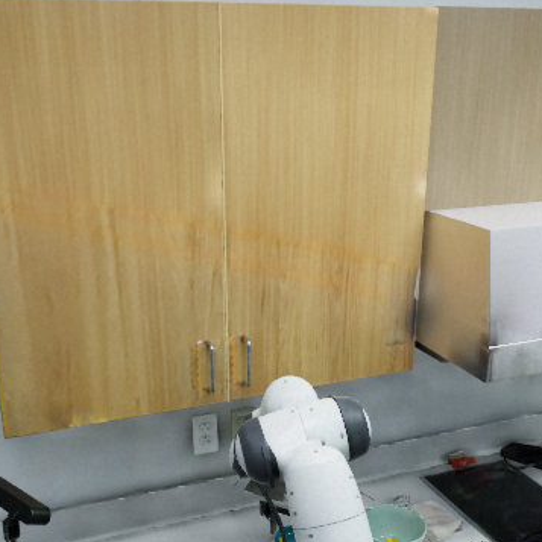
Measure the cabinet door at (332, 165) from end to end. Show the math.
Physical size ~ 76.1 cm
Edges: (328, 4), (338, 382)
Size in the image = sqrt((338 - 328)**2 + (382 - 4)**2) = 378 px
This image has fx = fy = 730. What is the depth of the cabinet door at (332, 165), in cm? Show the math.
Distance from the camera = focal length * physical size / size in the image = 730 * 76.1 / 378 = 147.0 cm
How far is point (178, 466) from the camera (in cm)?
193.4
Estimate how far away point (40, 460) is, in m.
1.789
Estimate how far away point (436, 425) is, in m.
2.208
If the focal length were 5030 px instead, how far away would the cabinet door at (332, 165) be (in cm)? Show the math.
Distance from the camera = focal length * physical size / size in the image = 5030 * 76.1 / 378 = 1012.7 cm
